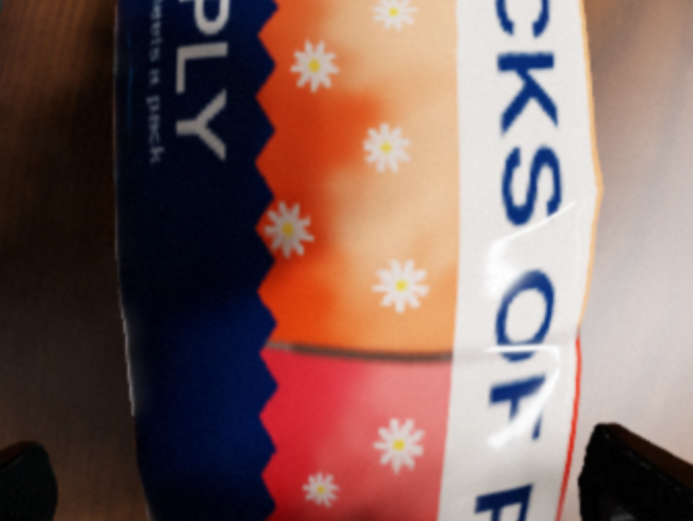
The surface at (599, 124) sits 11.9 cm from the camera.
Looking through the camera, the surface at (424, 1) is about 6.7 cm away.
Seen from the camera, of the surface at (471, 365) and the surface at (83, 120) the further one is the surface at (83, 120).
